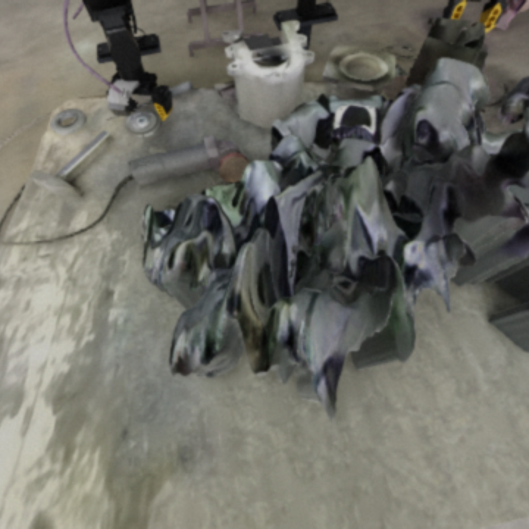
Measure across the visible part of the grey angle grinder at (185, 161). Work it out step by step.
True span: about 26.0 cm
Opposite edges: (133, 178), (237, 145)
Apparent span = sqrt((237 - 133)^2 + (178 - 145)^2) = 109 px
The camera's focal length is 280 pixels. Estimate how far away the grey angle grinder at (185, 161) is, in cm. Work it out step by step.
Depth = focal length * true span / apparent span = 280 * 26.0 / 109 = 66.8 cm
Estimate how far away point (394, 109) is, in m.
0.525
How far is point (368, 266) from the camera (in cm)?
31.5
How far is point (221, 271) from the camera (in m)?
0.406
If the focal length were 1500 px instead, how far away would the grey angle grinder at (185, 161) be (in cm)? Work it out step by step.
Depth = focal length * true span / apparent span = 1500 * 26.0 / 109 = 357.8 cm
